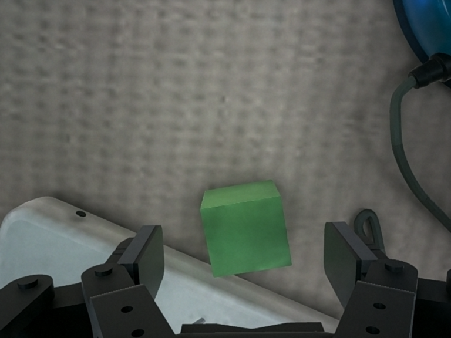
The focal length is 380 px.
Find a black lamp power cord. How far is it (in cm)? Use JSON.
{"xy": [393, 122], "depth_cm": 17.0}
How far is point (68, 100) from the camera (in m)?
0.191
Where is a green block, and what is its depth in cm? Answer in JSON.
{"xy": [249, 215], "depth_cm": 16.7}
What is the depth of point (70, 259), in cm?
17.7
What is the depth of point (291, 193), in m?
0.200
